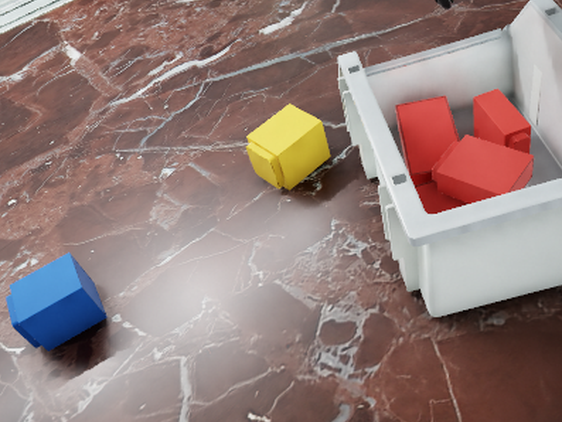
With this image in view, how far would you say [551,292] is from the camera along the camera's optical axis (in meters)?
0.303

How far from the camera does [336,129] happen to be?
423mm

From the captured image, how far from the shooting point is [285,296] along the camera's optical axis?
340 millimetres

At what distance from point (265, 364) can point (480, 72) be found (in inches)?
9.02

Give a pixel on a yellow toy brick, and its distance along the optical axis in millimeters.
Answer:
[281, 157], 373 millimeters

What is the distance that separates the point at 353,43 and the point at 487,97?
16.1 cm

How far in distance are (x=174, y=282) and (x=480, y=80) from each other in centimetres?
23.4

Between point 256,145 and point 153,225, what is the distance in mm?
88

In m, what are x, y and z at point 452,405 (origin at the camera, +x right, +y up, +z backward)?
(0.079, -0.089, -0.278)

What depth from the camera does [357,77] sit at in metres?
0.325

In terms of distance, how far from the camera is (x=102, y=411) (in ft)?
1.051

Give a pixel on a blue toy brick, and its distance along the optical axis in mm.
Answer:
[58,312], 340 mm

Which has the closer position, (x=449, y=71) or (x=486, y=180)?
(x=486, y=180)

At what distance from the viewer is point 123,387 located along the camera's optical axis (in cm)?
32.7

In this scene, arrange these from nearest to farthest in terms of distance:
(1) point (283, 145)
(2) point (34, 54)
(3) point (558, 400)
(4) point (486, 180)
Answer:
(3) point (558, 400), (4) point (486, 180), (1) point (283, 145), (2) point (34, 54)

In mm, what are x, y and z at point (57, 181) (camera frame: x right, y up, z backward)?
(-169, 22, -459)

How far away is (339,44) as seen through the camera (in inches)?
19.30

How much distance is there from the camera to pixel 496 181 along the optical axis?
302mm

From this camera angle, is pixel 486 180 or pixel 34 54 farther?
pixel 34 54

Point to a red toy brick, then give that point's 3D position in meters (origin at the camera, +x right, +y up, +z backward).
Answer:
[474,176], at (0.099, 0.018, -0.308)
